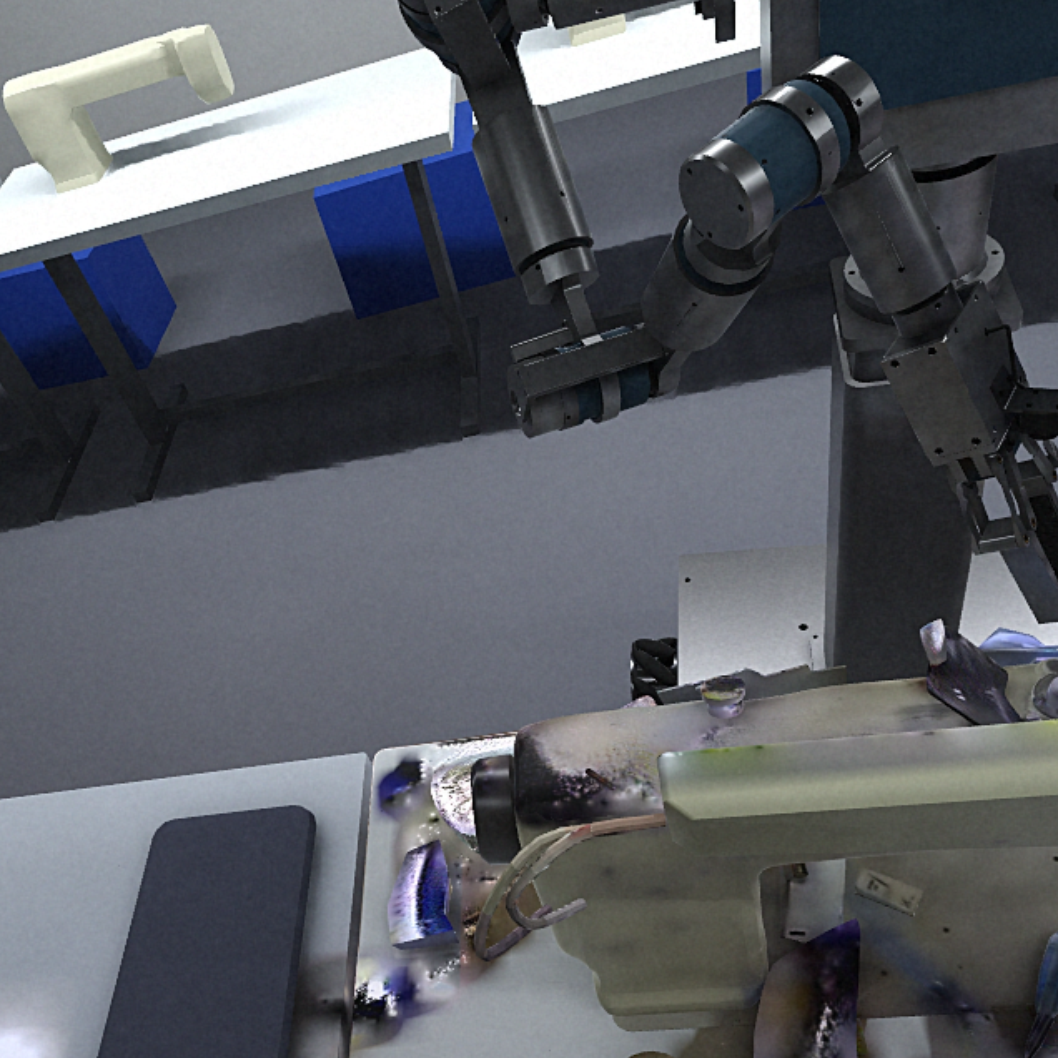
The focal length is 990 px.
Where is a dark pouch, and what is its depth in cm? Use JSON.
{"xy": [795, 1033], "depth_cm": 69.8}
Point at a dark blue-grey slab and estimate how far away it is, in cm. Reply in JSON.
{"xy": [222, 1017], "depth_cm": 82.2}
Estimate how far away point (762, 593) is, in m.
1.549
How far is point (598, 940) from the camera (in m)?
0.690
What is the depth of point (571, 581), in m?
2.123
